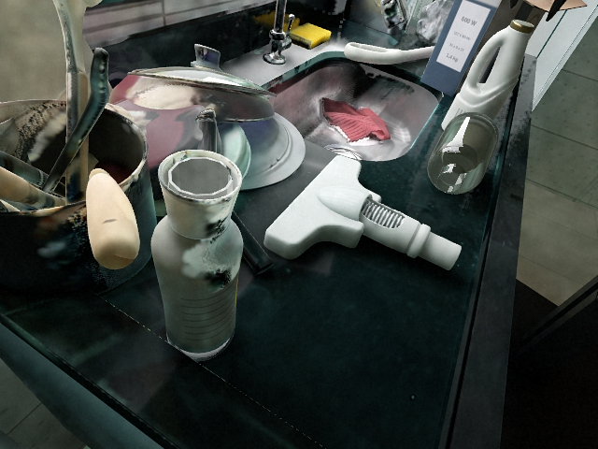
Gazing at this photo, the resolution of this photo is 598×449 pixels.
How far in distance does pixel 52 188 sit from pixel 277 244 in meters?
0.21

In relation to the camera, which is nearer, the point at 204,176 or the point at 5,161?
the point at 204,176

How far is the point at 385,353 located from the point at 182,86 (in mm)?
373

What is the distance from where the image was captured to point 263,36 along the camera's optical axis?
0.81m

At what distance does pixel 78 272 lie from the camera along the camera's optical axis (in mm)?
288

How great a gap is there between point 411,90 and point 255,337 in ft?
2.57

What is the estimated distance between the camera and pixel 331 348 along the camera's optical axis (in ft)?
1.07

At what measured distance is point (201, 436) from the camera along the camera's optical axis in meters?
0.24

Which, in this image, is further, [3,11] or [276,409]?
[3,11]

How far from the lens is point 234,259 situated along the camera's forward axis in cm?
22.5

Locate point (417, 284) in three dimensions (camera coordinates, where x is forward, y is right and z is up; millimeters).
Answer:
(396, 131, -67)

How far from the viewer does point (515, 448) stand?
0.92 meters

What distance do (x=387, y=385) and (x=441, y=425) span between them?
50mm

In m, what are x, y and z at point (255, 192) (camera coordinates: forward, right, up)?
(0.459, -0.056, 0.041)

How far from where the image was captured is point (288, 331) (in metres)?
0.33

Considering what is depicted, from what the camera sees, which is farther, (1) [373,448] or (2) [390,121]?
(2) [390,121]

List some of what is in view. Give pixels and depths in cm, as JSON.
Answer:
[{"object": "pink cloth", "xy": [338, 115], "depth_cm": 92.4}, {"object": "wooden utensil", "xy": [106, 220], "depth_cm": 12.3}, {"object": "grey bottle", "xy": [206, 269], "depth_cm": 21.3}]

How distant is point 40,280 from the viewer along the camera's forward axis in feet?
0.93
